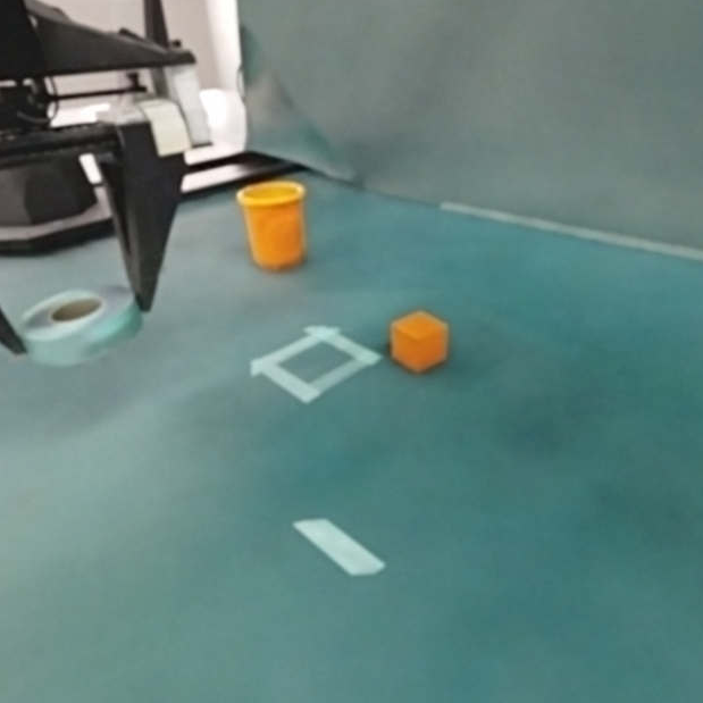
Is the distance from the camera to point 16,374 greater than the distance to the yellow orange cup at 285,236?
A. No
B. Yes
A.
How far is point 410,490 from where the picture was taken?
A. 0.24 metres
B. 0.73 metres
C. 0.42 metres
A.
Of point 412,591 and the orange cube at 416,342, which sits deeper in the scene?
A. point 412,591
B. the orange cube at 416,342
B.
Next: point 11,299 or point 681,438, which is closer to the camera?
A. point 681,438
B. point 11,299
A.
I need to know: is point 243,519 over 0.5 metres from the camera?
A. No
B. Yes
A.
How far is point 165,484 away from the orange cube at 416,342?
A. 0.16 metres
B. 0.11 metres
A.
